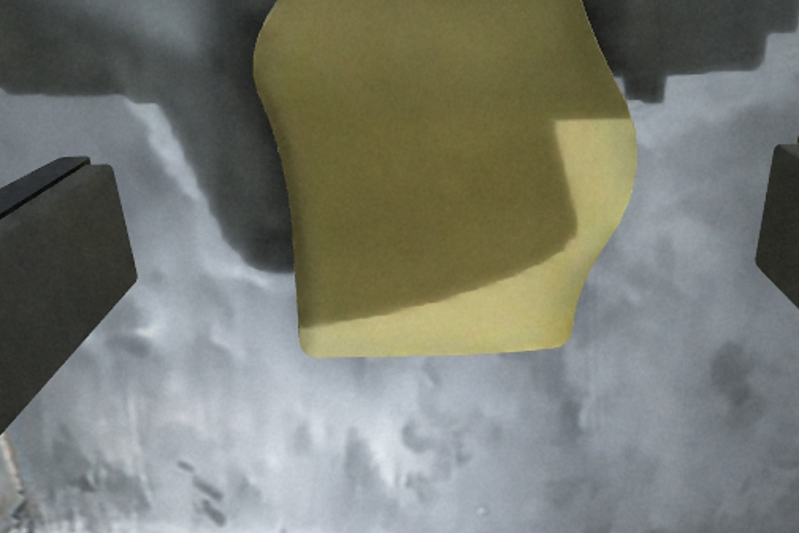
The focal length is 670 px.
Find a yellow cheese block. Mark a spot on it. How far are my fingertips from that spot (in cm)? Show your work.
Where the fingertips would meet: at (441, 214), depth ≈ 9.0 cm
Yellow cheese block: at (406, 61), depth ≈ 12.0 cm
Forward = object depth - fingertip depth = 12.0 - 9.0 = 3.0 cm
Right of the fingertips ≈ -0.6 cm
Down from the fingertips ≈ -2.8 cm
Distance = sqrt(forward^2 + right^2 + down^2) = sqrt(3.0^2 + (-0.6)^2 + (-2.8)^2) = 4.1 cm
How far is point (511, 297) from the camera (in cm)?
13.7
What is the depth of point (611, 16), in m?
0.134
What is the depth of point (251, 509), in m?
0.186
